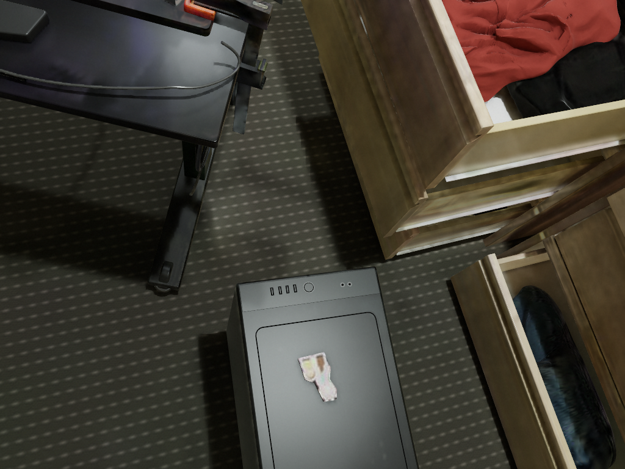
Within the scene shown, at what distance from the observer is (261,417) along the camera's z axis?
0.790 m

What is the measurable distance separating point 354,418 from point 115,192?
0.849 meters

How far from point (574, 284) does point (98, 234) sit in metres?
1.083

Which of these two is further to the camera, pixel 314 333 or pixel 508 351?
pixel 508 351

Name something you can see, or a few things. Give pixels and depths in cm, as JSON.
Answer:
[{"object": "black box", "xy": [258, 346], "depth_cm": 82.2}]

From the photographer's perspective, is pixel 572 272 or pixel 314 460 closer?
pixel 314 460

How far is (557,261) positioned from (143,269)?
3.101 feet

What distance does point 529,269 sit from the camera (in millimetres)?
1406

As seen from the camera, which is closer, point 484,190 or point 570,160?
point 484,190

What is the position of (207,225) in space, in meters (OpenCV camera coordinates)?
(-0.262, -0.024, 1.355)

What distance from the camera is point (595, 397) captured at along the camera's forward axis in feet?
4.108

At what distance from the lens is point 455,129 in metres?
0.758

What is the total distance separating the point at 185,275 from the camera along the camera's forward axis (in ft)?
4.279

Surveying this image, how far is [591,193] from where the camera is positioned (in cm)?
119.6

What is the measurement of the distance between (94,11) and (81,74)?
0.088m

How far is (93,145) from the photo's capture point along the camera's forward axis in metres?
1.369

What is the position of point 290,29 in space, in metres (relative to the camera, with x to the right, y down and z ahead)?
(-0.064, -0.603, 1.597)

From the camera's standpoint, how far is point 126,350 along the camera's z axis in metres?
1.225
